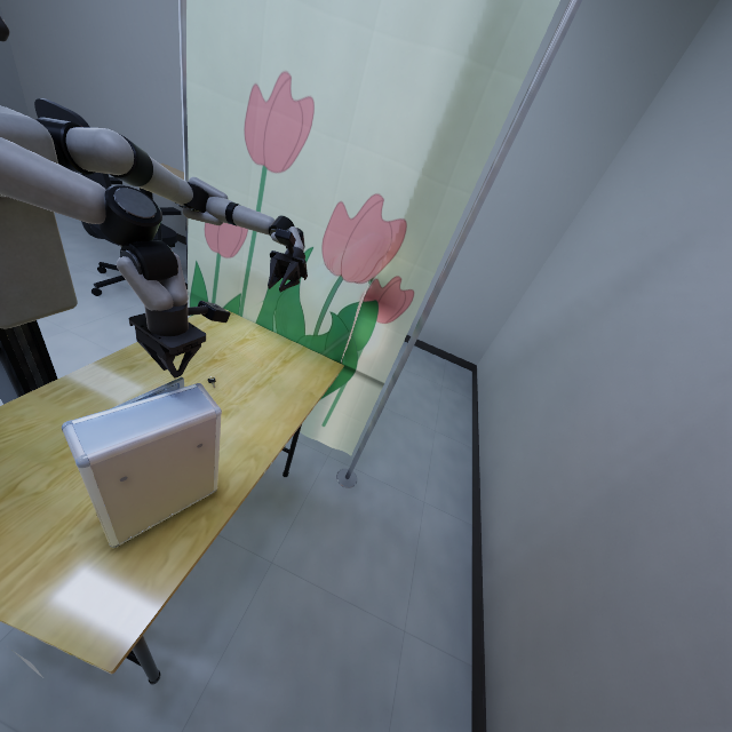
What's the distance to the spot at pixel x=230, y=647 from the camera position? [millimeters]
about 1028 mm

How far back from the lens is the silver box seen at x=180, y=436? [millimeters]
about 501 mm

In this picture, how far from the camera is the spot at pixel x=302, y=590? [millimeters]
about 1214 mm

